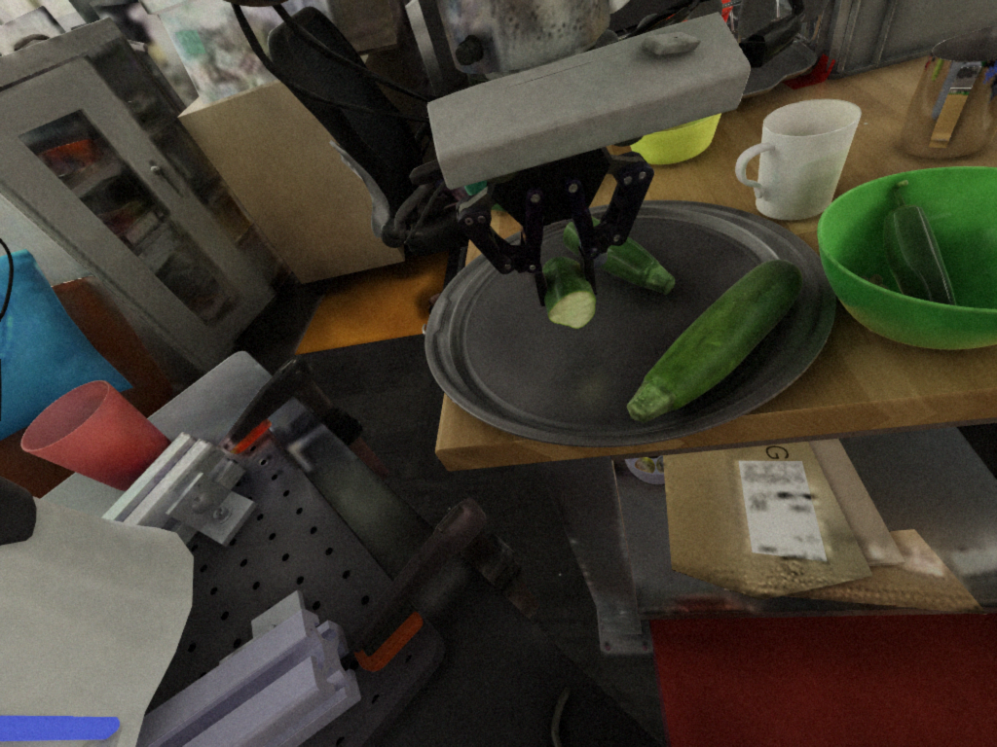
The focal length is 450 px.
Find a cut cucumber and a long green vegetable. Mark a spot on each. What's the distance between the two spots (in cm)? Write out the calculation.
Cut cucumber: at (566, 302), depth: about 35.2 cm
Long green vegetable: at (762, 305), depth: about 33.0 cm
Difference in the image plane: about 14.1 cm
Depth difference = 35.2 - 33.0 = 2.2 cm
Total distance = sqrt(difference in the image plane^2 + depth difference^2) = sqrt(14.1^2 + 2.2^2) = 14.3 cm
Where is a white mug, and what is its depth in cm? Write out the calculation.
Position in the image: (793, 166)
Edges: (760, 143), (842, 170)
Size in pixels = sqrt((842 - 760)^2 + (170 - 143)^2) = 86 px
Real size: about 7.7 cm
Distance = focal length * real size / size in pixels = 450 * 7.7 / 86 = 40.3 cm
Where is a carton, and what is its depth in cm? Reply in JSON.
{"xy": [795, 548], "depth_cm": 68.0}
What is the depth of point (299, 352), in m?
1.86
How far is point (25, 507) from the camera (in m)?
0.21
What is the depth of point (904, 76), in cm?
55.9
